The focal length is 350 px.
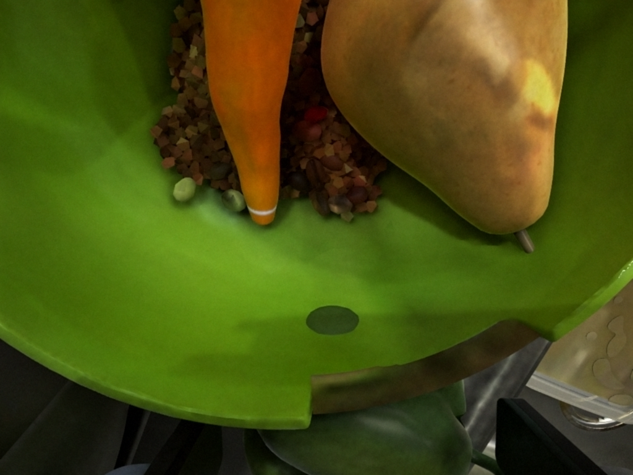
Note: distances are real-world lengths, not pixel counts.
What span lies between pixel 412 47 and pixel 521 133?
0.04 metres

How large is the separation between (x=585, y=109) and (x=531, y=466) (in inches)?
4.02

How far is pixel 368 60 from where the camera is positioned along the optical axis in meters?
0.09

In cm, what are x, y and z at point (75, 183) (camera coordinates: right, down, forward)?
(-7.8, -1.7, 11.2)

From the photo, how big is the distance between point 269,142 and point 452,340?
85 mm

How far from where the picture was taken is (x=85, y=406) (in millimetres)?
104

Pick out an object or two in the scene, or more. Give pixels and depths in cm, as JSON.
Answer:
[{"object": "coffee bean", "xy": [299, 183], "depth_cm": 14.3}, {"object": "orange carrot", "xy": [248, 96], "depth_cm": 10.3}]

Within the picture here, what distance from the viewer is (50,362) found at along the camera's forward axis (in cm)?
7.6

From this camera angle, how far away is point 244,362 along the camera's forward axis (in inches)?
4.06

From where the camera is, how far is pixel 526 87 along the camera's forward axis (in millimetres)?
83

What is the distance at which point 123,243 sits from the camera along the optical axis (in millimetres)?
116

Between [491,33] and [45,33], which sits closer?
[491,33]

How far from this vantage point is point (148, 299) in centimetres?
10.9

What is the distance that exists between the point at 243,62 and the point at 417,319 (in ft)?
0.30

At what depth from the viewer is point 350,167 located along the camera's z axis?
5.61 inches

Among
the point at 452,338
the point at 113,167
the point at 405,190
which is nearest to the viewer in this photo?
the point at 452,338

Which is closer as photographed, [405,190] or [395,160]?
[395,160]

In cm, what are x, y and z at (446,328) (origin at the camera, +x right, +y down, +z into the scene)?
(3.9, 2.7, 10.5)
